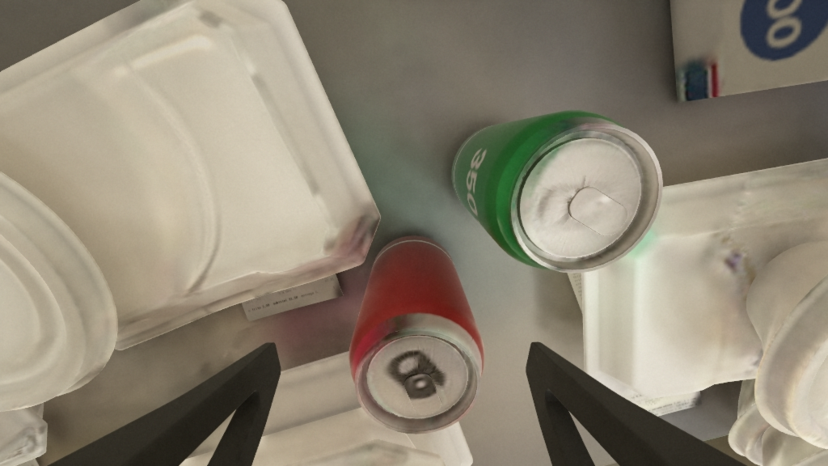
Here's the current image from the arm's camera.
- Would you need to slide right to line up with the green can at <563, 205>? Answer yes or no.
- yes
- what correction lines the end effector up with the point at <242, 125>? horizontal and vertical
Tell me briefly.
- 7.4 cm left and 7.2 cm up, then it's aligned.
- Could you work out the full three-part move from my fingertips to the red can at <396, 369>? Tell me briefly.
- Looks like 0.4 cm left, 2.5 cm down and 1.7 cm forward.
- In the image from the wrist camera, what shift lines the gripper up on the point at <648, 23>? Tell me briefly.
- 16.1 cm right and 13.0 cm up, roughly.
- What forward distance along the gripper's axis separates the fingertips from the green can at <563, 205>? Tell me briefly.
- Looks like 2.6 cm.
